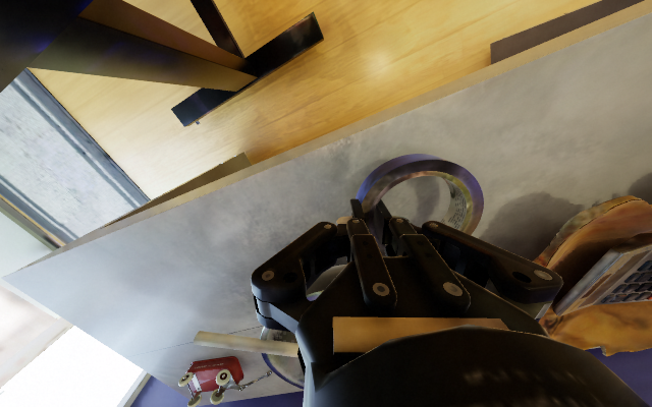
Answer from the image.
- Estimate the left/right move needed to align the gripper with the grey calculator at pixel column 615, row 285.
- 27.3 cm to the right
- does the gripper need to shift right to line up with the red toy cart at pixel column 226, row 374
- Nope
- How far forward of the tool tip is the red toy cart, along the tool axis?
- Around 3.3 cm
- How far is it, along the gripper's heading, from the fingertips to the grey calculator?
- Around 0.6 cm
- As seen by the hand camera, should the hand move up or down to line up on the red toy cart?
- Down
